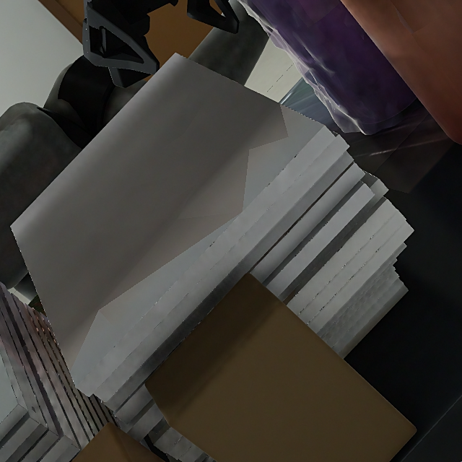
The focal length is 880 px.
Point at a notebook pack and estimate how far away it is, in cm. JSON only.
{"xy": [203, 208], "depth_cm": 43.6}
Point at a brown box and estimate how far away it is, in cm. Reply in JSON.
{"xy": [255, 382], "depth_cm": 38.3}
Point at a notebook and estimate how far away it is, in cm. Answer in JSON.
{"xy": [34, 453], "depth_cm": 46.6}
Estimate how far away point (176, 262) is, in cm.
42.0
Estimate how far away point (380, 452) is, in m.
0.421
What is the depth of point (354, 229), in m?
0.437
